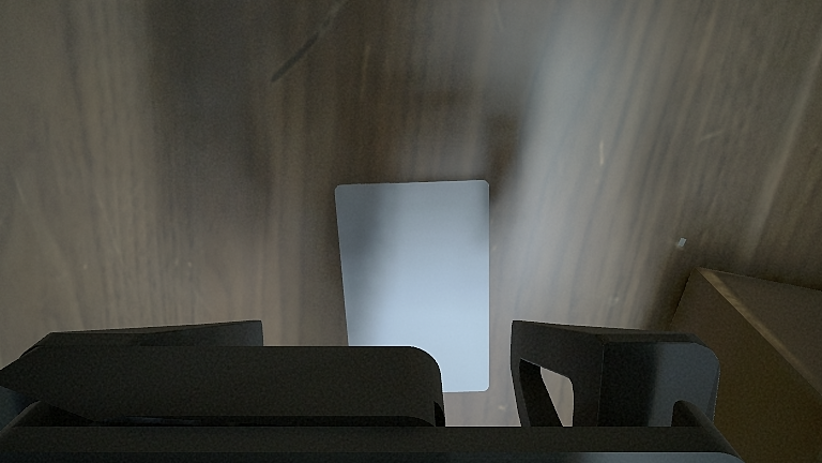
Prompt: gripper-frame offset to the white card at 414,260? A rough figure will do.
Response: Right: 0 inches, up: 0 inches, forward: 2 inches.

Prompt: How far would my fingertips travel in a straight line to get to point 641,292? A rough figure will do.
Response: Around 4 inches.

Prompt: Gripper aimed at point 503,16, within 2 inches? (yes/no)
Response: No.

